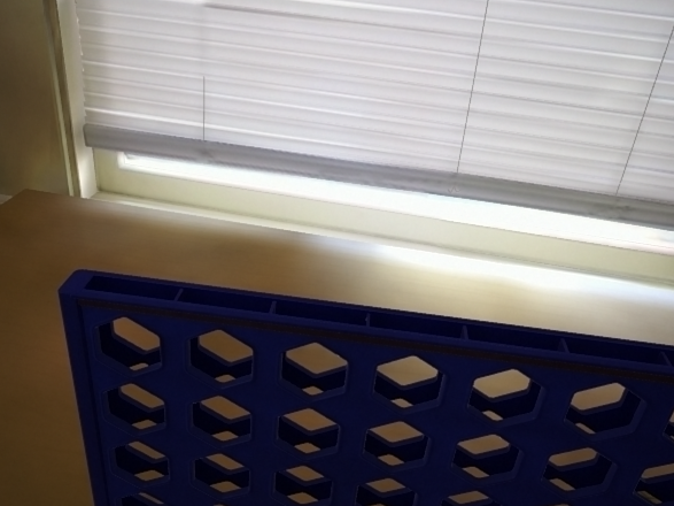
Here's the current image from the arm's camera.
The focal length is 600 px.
**Question:** Measure how much further back pixel (506, 281) is relative to the blue gameboard located at (346, 444). Report lengths in inches. Format: JSON
**Answer:** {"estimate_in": 19.0}

**Question:** How far into the scene is pixel (21, 38), counting from the camera, in inches? Format: JSON
**Answer:** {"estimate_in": 29.0}

**Question:** Tell me the distance from the viewpoint to pixel (358, 375). Report lengths in inches. Format: JSON
**Answer:** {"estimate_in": 8.6}

**Question:** Pixel (377, 362) is how far from the blue gameboard located at (346, 444), in inches? Format: JSON
**Answer:** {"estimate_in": 1.7}

**Question:** How far back from the lens is pixel (576, 300), in inches? Format: JSON
**Answer:** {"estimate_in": 27.4}

**Question:** how far away is pixel (123, 355) from the camera in this shot
Report lengths in inches. Format: JSON
**Answer:** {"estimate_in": 9.5}

